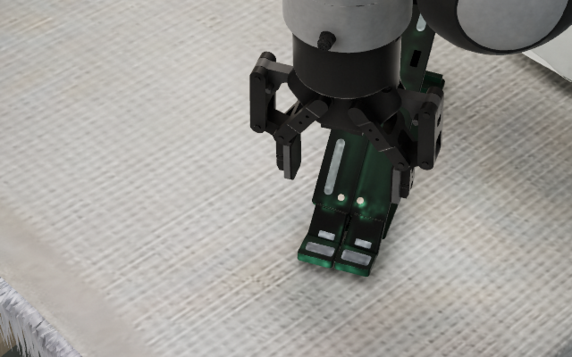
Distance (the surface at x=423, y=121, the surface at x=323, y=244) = 7 inches
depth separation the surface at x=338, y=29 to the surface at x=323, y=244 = 8 inches
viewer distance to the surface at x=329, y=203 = 50 inches
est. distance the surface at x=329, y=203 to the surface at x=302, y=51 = 8 inches
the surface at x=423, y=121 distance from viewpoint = 45 inches
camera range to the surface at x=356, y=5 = 41 inches
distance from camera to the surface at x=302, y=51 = 43 inches
